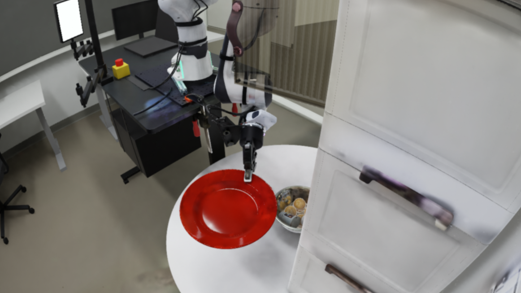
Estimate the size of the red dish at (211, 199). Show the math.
Actual span ~ 26.0 cm
Edges: (179, 209), (277, 209)
Span in the image = 277 - 179 = 98 px
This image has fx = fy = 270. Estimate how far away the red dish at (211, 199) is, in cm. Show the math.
Depth = focal length * actual span / span in the image = 270 * 26.0 / 98 = 71.6 cm
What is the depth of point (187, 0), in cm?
82.9
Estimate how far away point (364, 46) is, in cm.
28.5
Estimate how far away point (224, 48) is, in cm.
72.9
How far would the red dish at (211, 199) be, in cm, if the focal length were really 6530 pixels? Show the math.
Depth = focal length * actual span / span in the image = 6530 * 26.0 / 98 = 1732.4 cm
